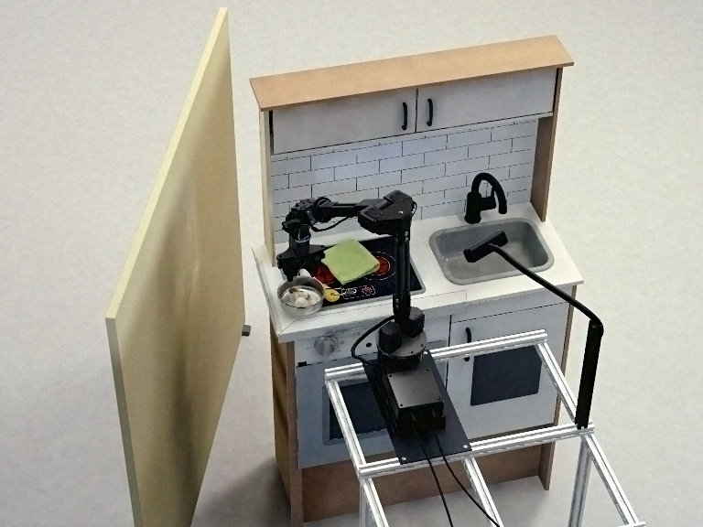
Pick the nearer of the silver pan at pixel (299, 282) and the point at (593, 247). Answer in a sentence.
Weighing the silver pan at pixel (299, 282) against the point at (593, 247) for camera distance, the nearer is the silver pan at pixel (299, 282).
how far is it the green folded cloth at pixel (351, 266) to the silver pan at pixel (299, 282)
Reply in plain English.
Straight-line distance, the green folded cloth at pixel (351, 266) to the silver pan at pixel (299, 282): 0.12 m.
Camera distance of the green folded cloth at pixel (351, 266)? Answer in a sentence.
The camera's distance to the green folded cloth at pixel (351, 266) comes out to 3.19 m.
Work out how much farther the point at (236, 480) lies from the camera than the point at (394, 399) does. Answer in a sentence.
The camera's distance to the point at (236, 480) is greater than its distance to the point at (394, 399) by 0.81 m.
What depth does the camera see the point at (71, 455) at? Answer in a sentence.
From the look of it, the point at (71, 455) is 3.70 m from the camera.
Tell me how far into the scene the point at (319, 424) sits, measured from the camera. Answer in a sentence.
Relative to the camera, the point at (319, 424) sits at a depth of 3.26 m.
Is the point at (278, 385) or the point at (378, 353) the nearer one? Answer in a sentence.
Measured from the camera, the closer of the point at (278, 385) and the point at (378, 353) is the point at (378, 353).
